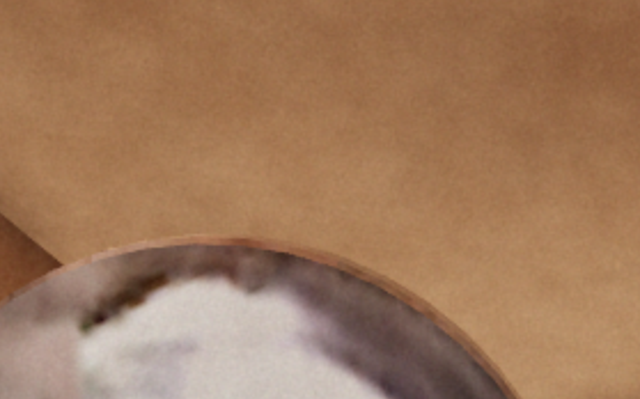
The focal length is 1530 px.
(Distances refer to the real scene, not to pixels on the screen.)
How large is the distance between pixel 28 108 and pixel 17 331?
0.06 metres

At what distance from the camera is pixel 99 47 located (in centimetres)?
13.5

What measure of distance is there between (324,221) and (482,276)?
1.7 cm

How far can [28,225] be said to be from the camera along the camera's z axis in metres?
0.16

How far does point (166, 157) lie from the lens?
0.14 meters

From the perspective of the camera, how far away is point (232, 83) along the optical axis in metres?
0.14

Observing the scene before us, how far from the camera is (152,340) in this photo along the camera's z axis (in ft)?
0.27

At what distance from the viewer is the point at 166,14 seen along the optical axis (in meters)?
0.13

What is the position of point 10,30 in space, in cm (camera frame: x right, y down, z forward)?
(-2.7, -1.5, 13.6)

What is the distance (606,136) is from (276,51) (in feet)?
0.10

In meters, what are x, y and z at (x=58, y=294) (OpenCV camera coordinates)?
(-0.014, 0.005, 0.083)

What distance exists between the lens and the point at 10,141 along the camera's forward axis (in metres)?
0.15

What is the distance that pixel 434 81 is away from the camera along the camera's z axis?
13.0 cm

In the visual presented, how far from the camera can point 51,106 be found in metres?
0.14

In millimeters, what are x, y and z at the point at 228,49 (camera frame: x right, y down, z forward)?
(-8, -13, 132)
